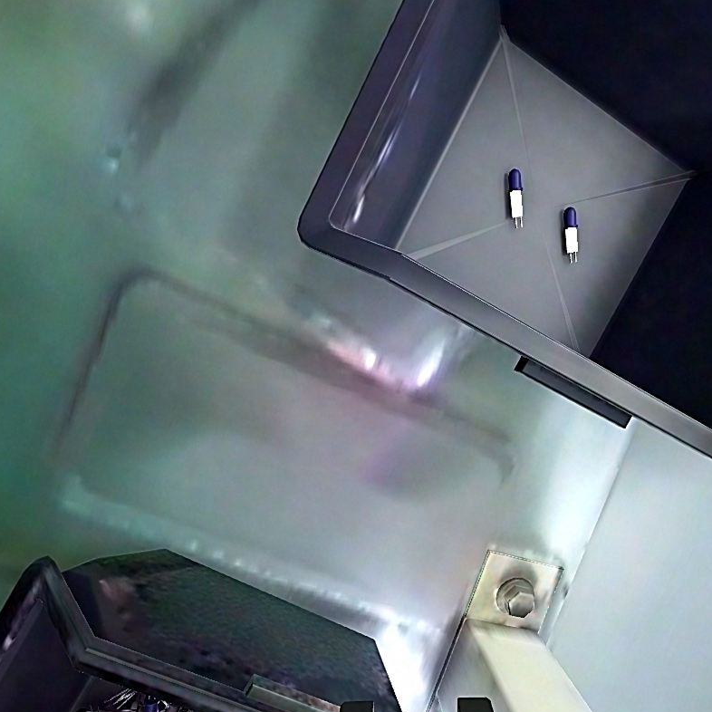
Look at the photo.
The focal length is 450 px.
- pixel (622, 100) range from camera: 18.1 centimeters
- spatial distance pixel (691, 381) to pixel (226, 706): 18.0 centimeters
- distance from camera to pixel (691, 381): 14.9 centimeters
